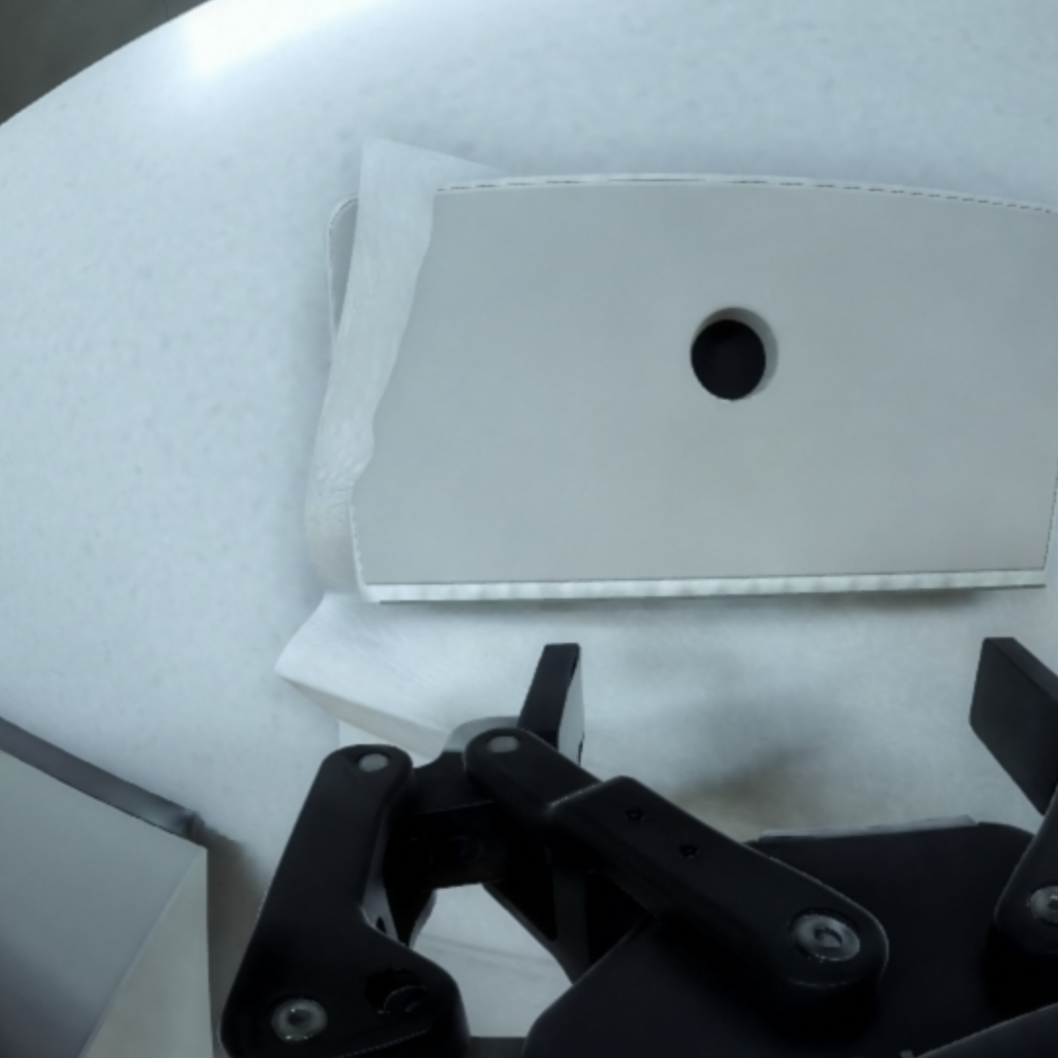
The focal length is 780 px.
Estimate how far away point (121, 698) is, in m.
0.238
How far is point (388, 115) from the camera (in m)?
0.175
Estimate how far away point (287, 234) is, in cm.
18.5
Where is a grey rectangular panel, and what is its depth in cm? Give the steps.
Position in the image: (735, 382)
Edges: (714, 173), (714, 599)
Size in the image = 599 − 173 = 426 px
Actual size ≈ 9.7 cm
Depth = focal length × actual size / size in the image = 780 × 9.7 / 426 = 17.8 cm
